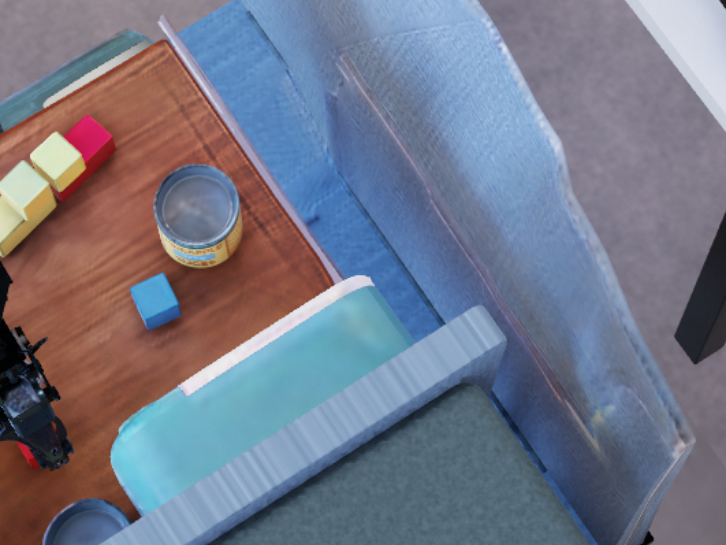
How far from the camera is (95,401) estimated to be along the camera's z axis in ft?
5.758

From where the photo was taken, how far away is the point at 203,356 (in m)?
1.766

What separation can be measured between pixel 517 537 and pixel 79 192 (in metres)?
0.556

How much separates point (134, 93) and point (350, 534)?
54.8 centimetres

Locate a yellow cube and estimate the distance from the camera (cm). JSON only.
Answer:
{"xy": [25, 184], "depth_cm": 175.0}

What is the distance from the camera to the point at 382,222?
6.748ft

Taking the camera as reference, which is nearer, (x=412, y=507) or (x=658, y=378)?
(x=412, y=507)

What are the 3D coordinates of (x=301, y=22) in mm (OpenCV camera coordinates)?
(-55, -221, 2032)

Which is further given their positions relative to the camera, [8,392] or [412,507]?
[8,392]

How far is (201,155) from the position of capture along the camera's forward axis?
181.9 cm

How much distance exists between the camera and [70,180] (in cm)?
177.4

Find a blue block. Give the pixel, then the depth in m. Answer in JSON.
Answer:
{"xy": [163, 299], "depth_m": 1.750}

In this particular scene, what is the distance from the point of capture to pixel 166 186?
1753 millimetres

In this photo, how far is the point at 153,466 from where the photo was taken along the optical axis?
1.589 metres

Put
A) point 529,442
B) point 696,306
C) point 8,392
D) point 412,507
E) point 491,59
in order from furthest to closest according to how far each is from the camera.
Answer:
point 696,306, point 529,442, point 491,59, point 8,392, point 412,507

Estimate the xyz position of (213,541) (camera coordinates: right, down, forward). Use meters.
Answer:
(-0.093, 0.167, 1.427)

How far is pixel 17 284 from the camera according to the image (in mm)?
1786

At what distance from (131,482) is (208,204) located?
0.823ft

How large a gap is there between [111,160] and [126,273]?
0.312 feet
